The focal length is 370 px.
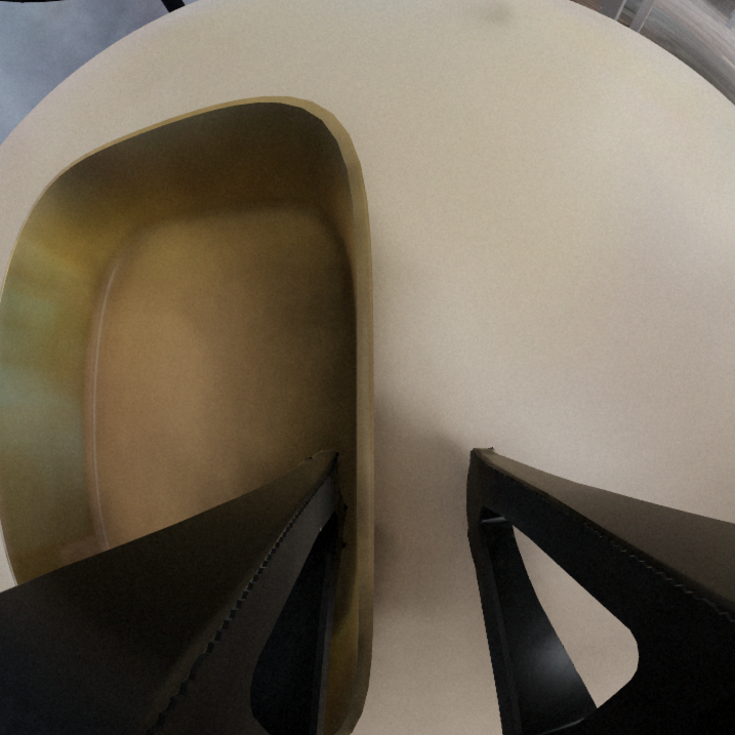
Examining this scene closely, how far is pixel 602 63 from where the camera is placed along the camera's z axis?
10.9cm

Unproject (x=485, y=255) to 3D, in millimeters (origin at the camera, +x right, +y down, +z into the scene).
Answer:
(37, -35, 106)

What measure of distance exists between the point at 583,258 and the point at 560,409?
51 millimetres

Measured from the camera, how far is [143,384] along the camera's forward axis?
11.2 cm

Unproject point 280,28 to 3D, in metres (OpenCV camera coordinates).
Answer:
(-0.046, -0.175, 0.128)

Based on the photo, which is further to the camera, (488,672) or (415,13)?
(415,13)

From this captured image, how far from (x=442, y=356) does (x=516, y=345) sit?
2.3 cm

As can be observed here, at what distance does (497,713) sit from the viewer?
89 mm

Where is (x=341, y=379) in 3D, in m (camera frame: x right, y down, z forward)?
(-0.007, 0.004, 0.105)

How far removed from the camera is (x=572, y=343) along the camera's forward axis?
0.331 feet

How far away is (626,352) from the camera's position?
3.88 inches

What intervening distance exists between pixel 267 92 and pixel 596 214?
0.140 metres

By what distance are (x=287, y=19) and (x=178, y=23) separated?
0.093 metres

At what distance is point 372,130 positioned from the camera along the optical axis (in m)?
0.115

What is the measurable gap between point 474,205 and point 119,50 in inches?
10.79

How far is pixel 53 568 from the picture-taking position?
8.1cm

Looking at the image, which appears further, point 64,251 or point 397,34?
point 397,34

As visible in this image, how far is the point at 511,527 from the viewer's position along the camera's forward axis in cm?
6.4

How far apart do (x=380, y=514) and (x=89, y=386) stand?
0.116 metres

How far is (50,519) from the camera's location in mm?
87
